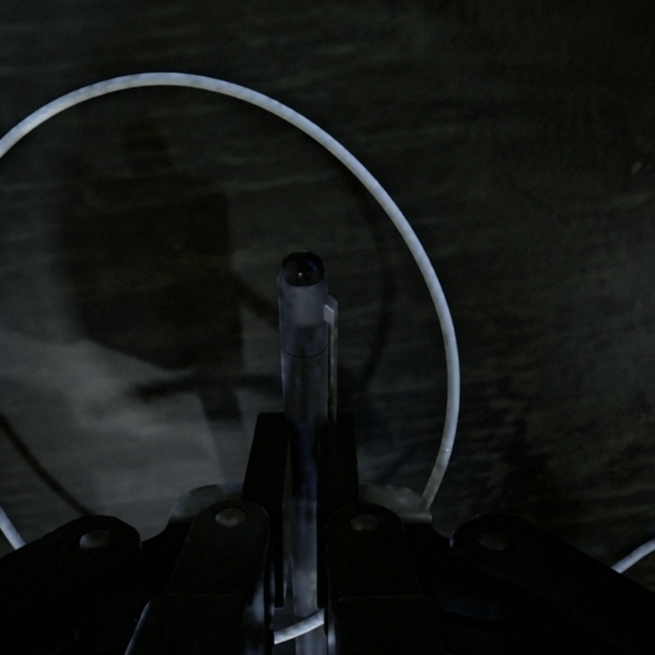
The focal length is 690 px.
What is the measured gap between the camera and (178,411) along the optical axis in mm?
198

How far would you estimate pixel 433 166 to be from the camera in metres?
0.178

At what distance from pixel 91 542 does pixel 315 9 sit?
0.131 m

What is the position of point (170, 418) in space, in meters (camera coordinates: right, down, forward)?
(-0.045, 0.026, 0.198)

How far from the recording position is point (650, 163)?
178mm

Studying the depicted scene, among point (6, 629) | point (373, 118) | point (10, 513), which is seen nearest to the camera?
point (6, 629)

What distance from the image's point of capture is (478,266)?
0.186 metres

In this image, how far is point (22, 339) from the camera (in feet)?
0.625

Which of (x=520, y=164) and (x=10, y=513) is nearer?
(x=520, y=164)

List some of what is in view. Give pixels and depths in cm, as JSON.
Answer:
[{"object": "white charger cable", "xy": [271, 105], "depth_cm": 16.6}]

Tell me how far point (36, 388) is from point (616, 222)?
16.4 cm

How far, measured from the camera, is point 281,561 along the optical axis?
11.6 cm

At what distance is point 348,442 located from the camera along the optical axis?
0.438 ft

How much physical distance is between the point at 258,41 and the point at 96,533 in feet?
0.400

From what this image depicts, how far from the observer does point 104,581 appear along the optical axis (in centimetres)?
9.4

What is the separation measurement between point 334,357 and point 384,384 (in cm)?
7.0

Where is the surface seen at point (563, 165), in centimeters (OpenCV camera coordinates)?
(6.1, -4.2, 17.8)

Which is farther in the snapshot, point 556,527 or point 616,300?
point 556,527
